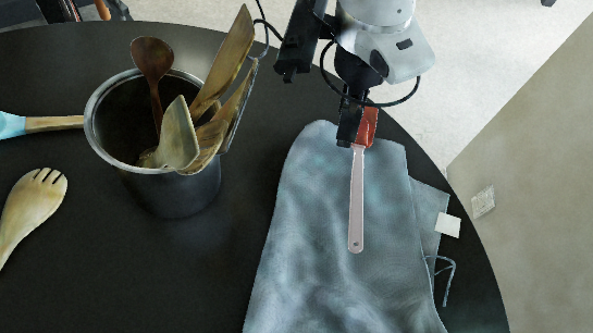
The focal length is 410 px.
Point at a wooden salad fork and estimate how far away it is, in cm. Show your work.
Pixel: (31, 205)
Edges: (5, 204), (33, 229)
Apparent span = sqrt((33 - 5)^2 + (229 - 204)^2) = 38 px
Real span ≈ 5.1 cm
Distance from the camera = focal length * real span / apparent span = 410 * 5.1 / 38 = 55.0 cm
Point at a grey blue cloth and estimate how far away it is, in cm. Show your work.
Pixel: (371, 328)
Edges: (259, 263), (435, 307)
Apparent span = sqrt((435 - 259)^2 + (307 - 263)^2) = 181 px
Real span ≈ 25.6 cm
Distance from the camera = focal length * real span / apparent span = 410 * 25.6 / 181 = 58.0 cm
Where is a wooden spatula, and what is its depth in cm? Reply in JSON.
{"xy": [181, 143], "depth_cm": 36.8}
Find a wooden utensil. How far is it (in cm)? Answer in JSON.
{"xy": [209, 94], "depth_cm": 46.4}
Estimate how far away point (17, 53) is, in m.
0.63
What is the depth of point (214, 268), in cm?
56.5
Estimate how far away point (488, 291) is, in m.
0.64
